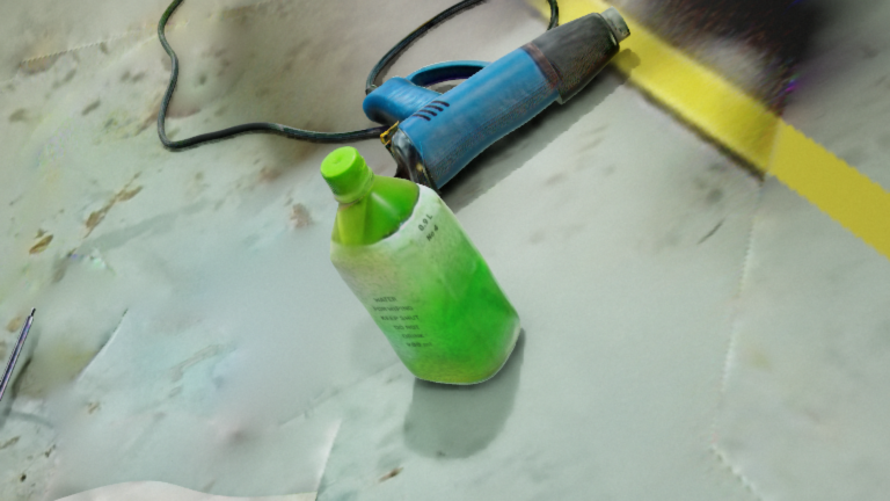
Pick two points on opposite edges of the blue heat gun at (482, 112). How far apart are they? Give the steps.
True size ≈ 20.1 cm
Edge pixels: (384, 145), (596, 75)
Size in the image = √((596 - 384)² + (145 - 75)²) = 223 px
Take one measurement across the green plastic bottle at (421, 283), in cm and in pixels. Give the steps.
True size ≈ 9.6 cm
Edge pixels: (373, 319), (474, 245)
Size in the image = √((474 - 373)² + (319 - 245)²) = 125 px
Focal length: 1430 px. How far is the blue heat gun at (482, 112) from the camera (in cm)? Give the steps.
Distance = focal length × true size / size in the image = 1430 × 20.1 / 223 = 128.9 cm
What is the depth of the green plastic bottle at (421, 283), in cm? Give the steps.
Distance = focal length × true size / size in the image = 1430 × 9.6 / 125 = 109.8 cm
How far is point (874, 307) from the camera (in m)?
0.977
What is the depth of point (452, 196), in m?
1.290
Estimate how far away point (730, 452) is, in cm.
95.0
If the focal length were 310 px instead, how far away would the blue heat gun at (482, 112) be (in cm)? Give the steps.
Distance = focal length × true size / size in the image = 310 × 20.1 / 223 = 27.9 cm
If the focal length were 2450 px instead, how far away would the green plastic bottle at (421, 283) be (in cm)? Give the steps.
Distance = focal length × true size / size in the image = 2450 × 9.6 / 125 = 188.2 cm
